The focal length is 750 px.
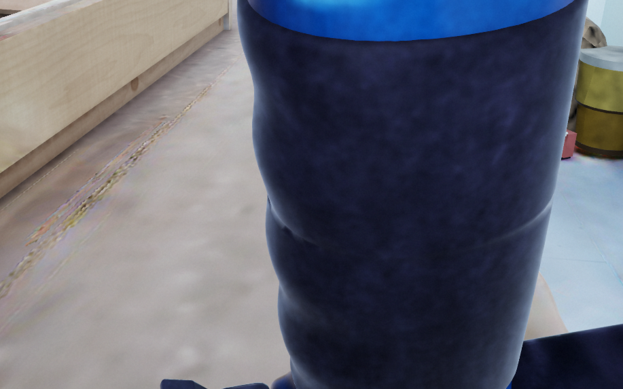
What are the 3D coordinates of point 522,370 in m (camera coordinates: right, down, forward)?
(0.056, 0.047, 0.198)

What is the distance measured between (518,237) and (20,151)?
18.69 inches

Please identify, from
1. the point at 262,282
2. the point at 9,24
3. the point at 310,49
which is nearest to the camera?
the point at 310,49

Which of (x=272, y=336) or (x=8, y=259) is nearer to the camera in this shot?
(x=272, y=336)

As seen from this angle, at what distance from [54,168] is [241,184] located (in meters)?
0.150

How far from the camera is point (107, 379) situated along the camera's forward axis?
1.159 feet

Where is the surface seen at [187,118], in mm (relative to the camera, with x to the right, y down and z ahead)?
(-119, -73, 714)

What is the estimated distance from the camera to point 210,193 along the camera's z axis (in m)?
0.556

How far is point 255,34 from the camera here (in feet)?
0.349

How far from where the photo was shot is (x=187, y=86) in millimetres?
814

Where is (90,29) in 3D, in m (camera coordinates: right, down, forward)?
(-0.186, -0.138, 0.628)

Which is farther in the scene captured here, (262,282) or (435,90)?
(262,282)

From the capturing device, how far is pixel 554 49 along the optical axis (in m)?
0.107

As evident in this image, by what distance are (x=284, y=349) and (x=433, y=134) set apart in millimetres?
290

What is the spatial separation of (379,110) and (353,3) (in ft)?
0.052

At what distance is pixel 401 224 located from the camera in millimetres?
116

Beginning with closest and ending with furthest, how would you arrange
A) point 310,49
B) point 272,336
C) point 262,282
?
point 310,49 → point 272,336 → point 262,282

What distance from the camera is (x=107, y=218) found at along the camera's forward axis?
511 millimetres

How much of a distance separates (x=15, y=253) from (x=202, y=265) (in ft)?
0.379

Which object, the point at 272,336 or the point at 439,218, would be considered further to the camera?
the point at 272,336

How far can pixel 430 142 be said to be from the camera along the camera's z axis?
107mm

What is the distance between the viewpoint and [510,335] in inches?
5.66

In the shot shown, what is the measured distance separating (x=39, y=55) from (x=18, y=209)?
0.116 metres
